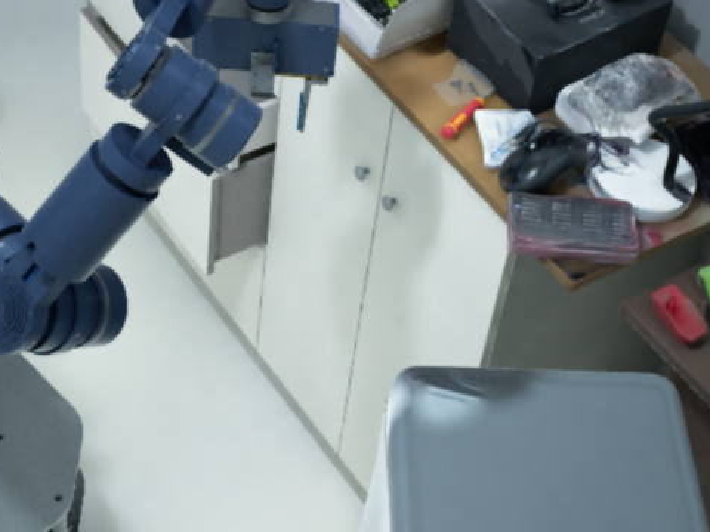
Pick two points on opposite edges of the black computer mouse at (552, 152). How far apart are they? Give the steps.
Real span ≈ 14.0 cm
Edge pixels: (500, 168), (603, 137)
Span in the image = sqrt((603 - 500)^2 + (168 - 137)^2) = 108 px
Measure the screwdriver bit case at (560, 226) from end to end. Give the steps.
Real span ≈ 16.1 cm
Edge pixels: (507, 222), (637, 232)
Span in the image = sqrt((637 - 507)^2 + (232 - 222)^2) = 130 px
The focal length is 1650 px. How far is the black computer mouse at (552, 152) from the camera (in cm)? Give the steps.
Depth = focal length * real span / span in the image = 1650 * 14.0 / 108 = 213.9 cm
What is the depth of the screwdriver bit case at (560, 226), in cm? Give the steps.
Depth = focal length * real span / span in the image = 1650 * 16.1 / 130 = 204.3 cm
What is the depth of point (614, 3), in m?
2.210
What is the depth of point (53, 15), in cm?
370.1
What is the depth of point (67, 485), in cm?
236.6
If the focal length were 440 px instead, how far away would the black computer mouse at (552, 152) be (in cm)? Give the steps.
Depth = focal length * real span / span in the image = 440 * 14.0 / 108 = 57.0 cm
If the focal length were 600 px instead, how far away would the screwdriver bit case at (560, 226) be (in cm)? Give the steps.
Depth = focal length * real span / span in the image = 600 * 16.1 / 130 = 74.3 cm
